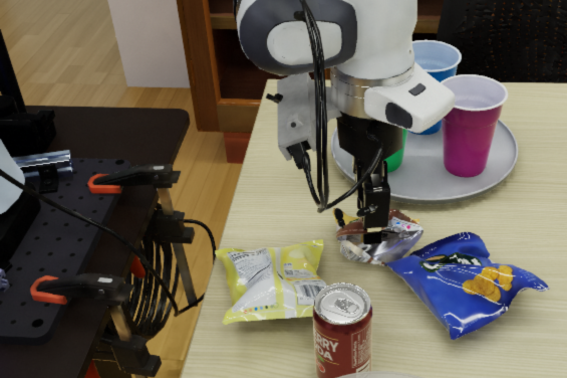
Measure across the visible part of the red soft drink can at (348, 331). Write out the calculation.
True span: about 5.7 cm
Endpoints: (313, 333), (372, 330)
Apparent span = sqrt((372 - 313)^2 + (333 - 330)^2) = 59 px
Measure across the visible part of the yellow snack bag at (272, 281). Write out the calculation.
True span: about 11.0 cm
Endpoints: (227, 286), (319, 277)
Apparent span = sqrt((319 - 227)^2 + (286 - 277)^2) = 92 px
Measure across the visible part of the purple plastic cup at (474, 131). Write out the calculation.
True span: about 13.7 cm
Endpoints: (473, 74), (476, 175)
Apparent span = sqrt((476 - 473)^2 + (175 - 74)^2) = 101 px
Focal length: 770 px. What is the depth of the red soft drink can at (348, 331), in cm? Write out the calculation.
Distance from the camera = focal length * true span / apparent span = 770 * 5.7 / 59 = 74.4 cm
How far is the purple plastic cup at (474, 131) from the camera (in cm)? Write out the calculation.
Distance from the camera = focal length * true span / apparent span = 770 * 13.7 / 101 = 104.4 cm
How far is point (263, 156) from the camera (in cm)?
111.6
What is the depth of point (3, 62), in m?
1.017
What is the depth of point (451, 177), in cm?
105.4
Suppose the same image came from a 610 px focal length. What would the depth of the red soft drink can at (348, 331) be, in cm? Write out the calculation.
Distance from the camera = focal length * true span / apparent span = 610 * 5.7 / 59 = 58.9 cm
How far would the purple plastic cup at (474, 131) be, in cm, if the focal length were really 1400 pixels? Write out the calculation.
Distance from the camera = focal length * true span / apparent span = 1400 * 13.7 / 101 = 189.9 cm
